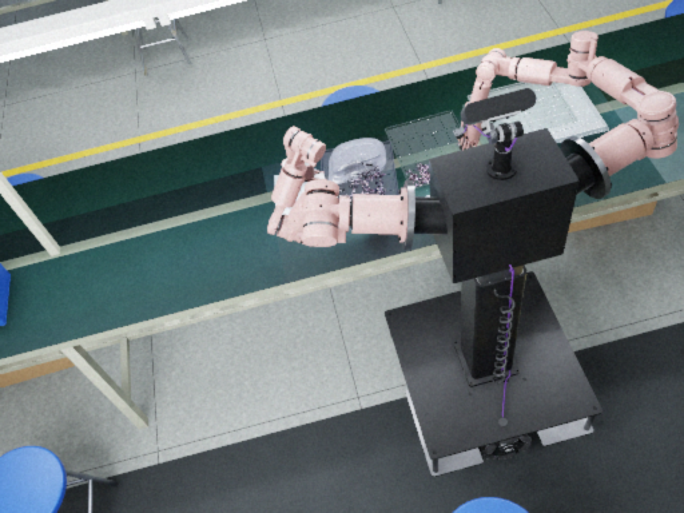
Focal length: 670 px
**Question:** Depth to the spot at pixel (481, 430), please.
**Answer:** About 2.14 m.

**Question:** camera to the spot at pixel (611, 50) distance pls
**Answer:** About 2.46 m.

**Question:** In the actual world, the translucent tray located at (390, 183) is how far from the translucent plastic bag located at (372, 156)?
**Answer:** About 0.11 m.

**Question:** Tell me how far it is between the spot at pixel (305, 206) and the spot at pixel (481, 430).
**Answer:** About 1.02 m.

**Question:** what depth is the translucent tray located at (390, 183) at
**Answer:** About 2.22 m.

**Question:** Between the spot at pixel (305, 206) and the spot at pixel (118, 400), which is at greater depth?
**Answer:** The spot at pixel (118, 400).

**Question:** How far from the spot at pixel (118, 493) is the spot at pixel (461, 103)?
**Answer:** About 1.91 m.

